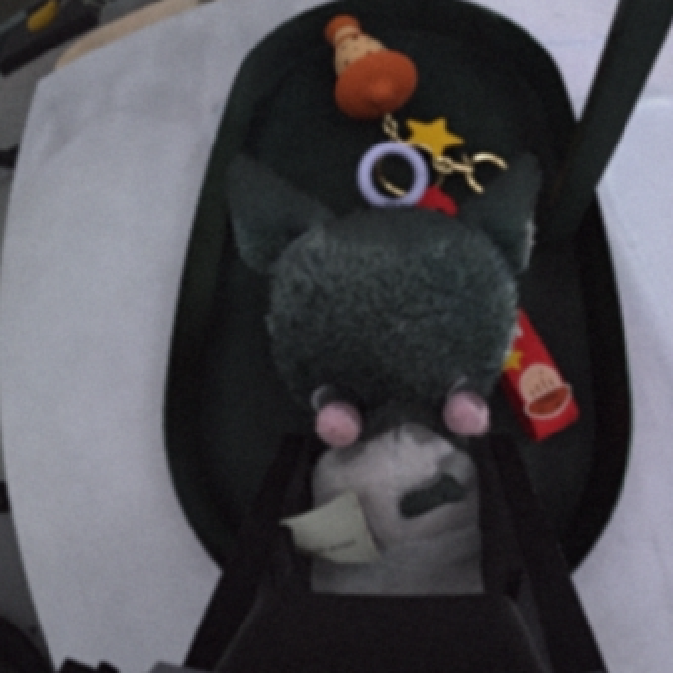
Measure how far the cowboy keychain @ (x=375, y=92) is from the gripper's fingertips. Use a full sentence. Right now, the cowboy keychain @ (x=375, y=92) is 15.7 cm from the gripper tips.
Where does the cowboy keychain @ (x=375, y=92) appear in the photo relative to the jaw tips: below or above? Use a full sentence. The cowboy keychain @ (x=375, y=92) appears above the jaw tips in the photo.
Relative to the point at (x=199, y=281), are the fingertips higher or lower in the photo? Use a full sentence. The fingertips are lower in the photo.
